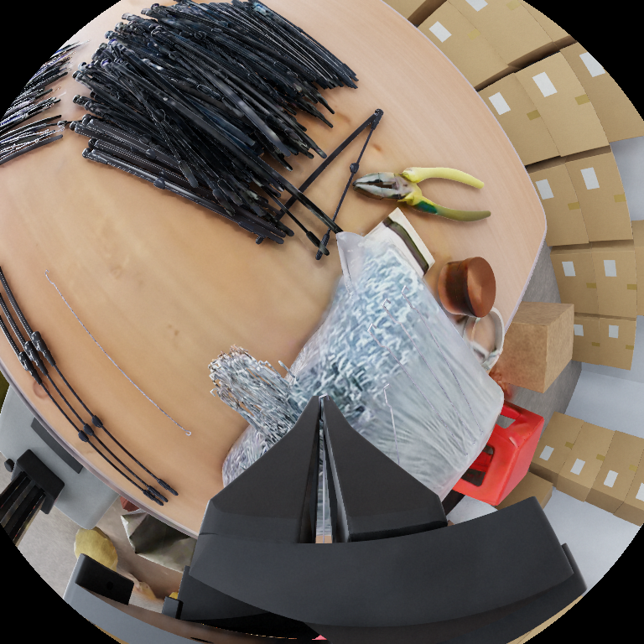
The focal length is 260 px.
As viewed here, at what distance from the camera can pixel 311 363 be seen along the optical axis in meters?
0.14

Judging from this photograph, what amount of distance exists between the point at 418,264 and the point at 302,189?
117 millimetres

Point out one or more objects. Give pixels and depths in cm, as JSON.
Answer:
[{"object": "pliers", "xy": [407, 191], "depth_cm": 21.0}, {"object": "thin black rod", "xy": [212, 131], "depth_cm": 12.8}, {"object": "white ring", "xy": [500, 326], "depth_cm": 27.9}, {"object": "red plastic stool", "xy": [524, 437], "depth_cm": 61.6}, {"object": "rib", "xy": [229, 104], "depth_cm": 12.6}]

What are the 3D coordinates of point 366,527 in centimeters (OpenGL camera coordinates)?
(0.8, -3.6, -3.5)

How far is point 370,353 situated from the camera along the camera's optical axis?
0.12m

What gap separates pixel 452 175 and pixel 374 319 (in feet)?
0.72

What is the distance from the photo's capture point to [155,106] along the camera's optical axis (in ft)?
0.39

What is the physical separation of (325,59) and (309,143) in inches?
5.68

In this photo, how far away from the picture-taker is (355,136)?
0.635 feet

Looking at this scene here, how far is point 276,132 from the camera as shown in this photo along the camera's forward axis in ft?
0.50

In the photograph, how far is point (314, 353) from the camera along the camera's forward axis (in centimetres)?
15.8

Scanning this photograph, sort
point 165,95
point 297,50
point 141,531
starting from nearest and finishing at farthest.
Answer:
point 165,95, point 297,50, point 141,531

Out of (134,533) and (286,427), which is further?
(134,533)

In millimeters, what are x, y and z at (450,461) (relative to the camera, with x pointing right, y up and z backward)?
(109, -118, -181)

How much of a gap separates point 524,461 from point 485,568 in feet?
3.27

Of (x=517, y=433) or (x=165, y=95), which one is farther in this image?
(x=517, y=433)

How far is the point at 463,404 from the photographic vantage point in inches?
6.50

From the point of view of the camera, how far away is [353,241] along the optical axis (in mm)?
165
